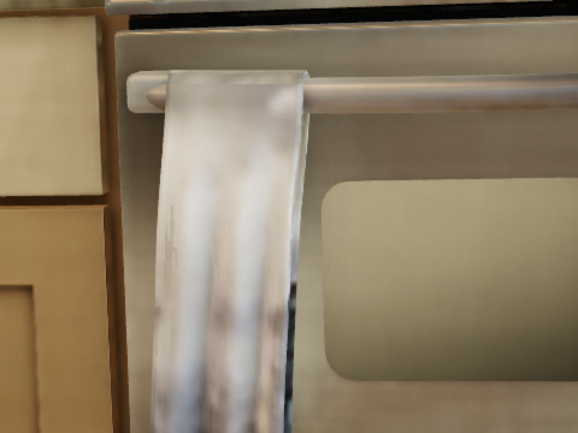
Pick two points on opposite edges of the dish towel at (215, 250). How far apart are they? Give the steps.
Real size ≈ 9.3 cm
Edges: (156, 247), (298, 255)
Size in the image = √((298 − 156)² + (255 − 247)²) = 142 px
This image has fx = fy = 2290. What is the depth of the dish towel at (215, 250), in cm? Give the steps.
Distance = focal length × real size ÷ size in the image = 2290 × 9.3 ÷ 142 = 150.0 cm
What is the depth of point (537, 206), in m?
1.489
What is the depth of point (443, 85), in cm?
141.3
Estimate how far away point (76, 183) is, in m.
1.630
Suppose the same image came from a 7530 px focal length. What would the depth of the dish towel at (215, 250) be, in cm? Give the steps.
Distance = focal length × real size ÷ size in the image = 7530 × 9.3 ÷ 142 = 493.2 cm
